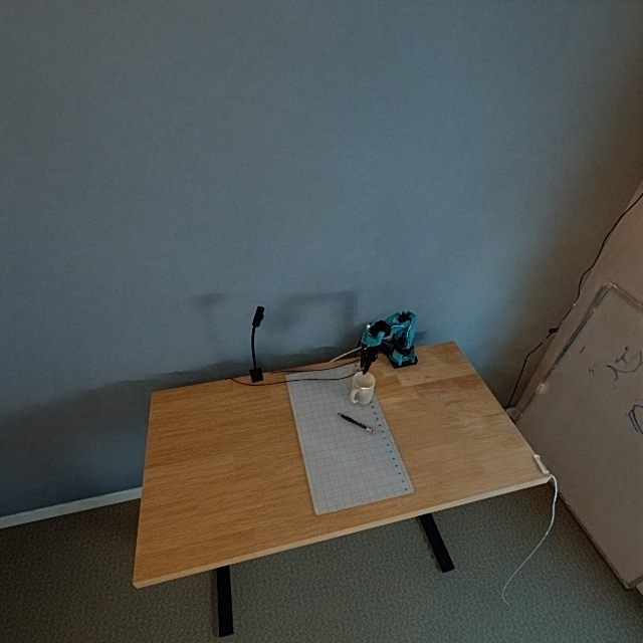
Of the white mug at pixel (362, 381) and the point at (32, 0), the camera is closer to the point at (32, 0).
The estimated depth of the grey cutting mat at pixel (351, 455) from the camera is 1.2 m.
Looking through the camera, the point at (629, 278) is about 1.6 m away.
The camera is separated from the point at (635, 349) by 1.6 m.
